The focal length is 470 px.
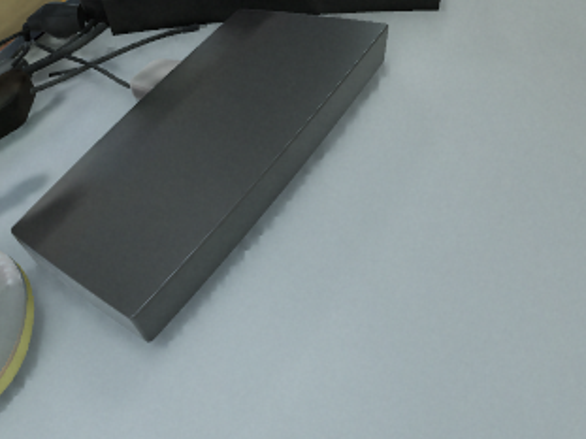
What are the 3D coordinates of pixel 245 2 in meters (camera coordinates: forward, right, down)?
(0.354, -0.033, -0.175)

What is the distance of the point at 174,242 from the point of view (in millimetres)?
213

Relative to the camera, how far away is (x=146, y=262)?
0.21m

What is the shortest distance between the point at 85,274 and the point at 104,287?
1.2cm

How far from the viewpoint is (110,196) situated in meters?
0.23

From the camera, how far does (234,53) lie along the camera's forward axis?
28.9 centimetres

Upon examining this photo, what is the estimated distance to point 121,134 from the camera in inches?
9.82

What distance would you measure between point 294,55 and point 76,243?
0.18 metres

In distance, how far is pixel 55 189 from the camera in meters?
0.23

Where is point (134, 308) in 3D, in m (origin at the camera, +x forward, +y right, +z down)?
(0.194, -0.067, 0.040)

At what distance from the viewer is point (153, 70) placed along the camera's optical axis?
30.6cm

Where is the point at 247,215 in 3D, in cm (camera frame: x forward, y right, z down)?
(24.3, -2.3, -0.2)

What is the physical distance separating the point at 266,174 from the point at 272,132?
27mm

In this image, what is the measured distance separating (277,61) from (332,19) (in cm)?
6.1

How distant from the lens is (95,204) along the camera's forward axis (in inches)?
8.78

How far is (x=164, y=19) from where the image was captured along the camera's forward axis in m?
0.35
